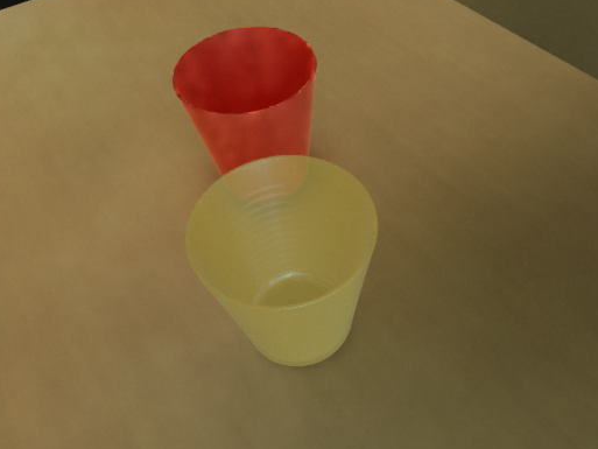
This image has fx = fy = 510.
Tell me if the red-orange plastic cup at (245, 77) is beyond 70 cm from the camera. No.
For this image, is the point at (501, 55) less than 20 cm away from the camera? No.
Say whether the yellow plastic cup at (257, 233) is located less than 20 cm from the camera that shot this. No.
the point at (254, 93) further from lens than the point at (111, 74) No.
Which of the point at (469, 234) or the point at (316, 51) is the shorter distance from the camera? The point at (469, 234).
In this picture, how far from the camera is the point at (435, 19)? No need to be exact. 42 cm.
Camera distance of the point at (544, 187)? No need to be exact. 31 cm.
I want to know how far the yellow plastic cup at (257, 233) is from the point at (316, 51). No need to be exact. 22 cm.
